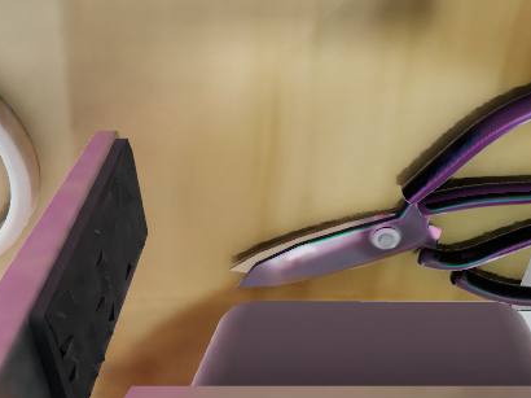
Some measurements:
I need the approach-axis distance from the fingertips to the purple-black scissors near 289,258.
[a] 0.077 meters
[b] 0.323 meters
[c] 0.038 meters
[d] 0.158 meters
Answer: [a] 0.077 meters
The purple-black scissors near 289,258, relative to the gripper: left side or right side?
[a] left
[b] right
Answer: [a] left
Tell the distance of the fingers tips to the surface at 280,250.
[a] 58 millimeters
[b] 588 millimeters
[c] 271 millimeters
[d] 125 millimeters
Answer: [d] 125 millimeters
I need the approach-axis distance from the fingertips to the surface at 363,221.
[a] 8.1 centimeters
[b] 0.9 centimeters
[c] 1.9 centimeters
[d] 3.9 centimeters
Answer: [a] 8.1 centimeters
